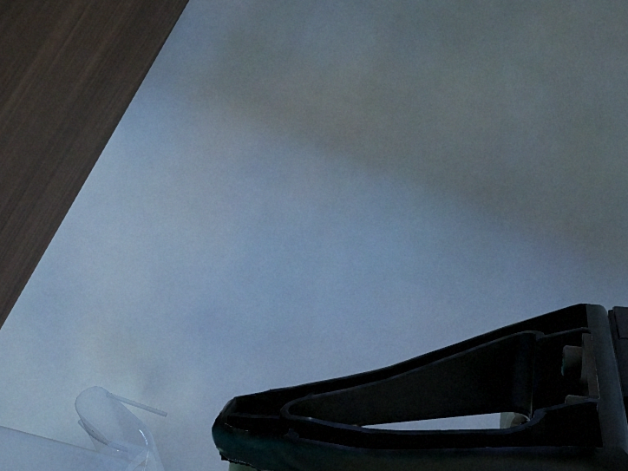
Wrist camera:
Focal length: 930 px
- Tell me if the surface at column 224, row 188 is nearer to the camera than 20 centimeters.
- no
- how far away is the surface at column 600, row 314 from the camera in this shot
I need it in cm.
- The depth is 18.2 centimeters.
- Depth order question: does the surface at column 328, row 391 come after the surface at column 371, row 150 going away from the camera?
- no
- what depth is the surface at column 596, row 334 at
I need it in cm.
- I'd estimate 17.1 centimeters.
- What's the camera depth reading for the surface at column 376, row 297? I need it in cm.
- 44.9 centimeters from the camera.
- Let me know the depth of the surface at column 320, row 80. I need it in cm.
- It's roughly 49.4 centimeters from the lens.
